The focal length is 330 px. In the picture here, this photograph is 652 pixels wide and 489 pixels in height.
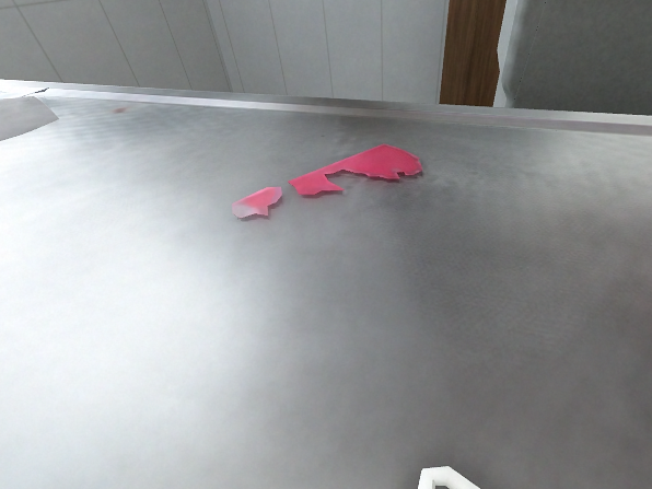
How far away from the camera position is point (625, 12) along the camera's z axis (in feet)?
0.819

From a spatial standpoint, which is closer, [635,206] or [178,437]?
[178,437]

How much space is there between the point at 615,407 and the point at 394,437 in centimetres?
5.6

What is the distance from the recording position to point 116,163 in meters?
0.212

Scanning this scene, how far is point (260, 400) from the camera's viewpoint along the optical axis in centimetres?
9.2

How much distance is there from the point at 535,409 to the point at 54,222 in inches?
8.05

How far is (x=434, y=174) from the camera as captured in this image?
16.4cm

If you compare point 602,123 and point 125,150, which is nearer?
point 602,123

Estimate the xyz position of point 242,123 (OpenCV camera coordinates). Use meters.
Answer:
(-0.055, -0.086, 0.242)

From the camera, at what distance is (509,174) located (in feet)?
0.512

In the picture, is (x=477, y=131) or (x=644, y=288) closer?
(x=644, y=288)

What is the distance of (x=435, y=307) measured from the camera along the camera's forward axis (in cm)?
10.5

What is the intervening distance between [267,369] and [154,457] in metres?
0.031

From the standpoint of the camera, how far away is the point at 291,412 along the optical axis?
8.9 cm

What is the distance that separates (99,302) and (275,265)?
0.060 meters

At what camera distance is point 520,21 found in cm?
28.4

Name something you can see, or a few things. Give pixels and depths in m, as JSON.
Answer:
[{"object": "white charging cable", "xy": [449, 478], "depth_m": 0.063}]

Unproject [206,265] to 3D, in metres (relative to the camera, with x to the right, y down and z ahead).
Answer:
(-0.044, 0.008, 0.135)
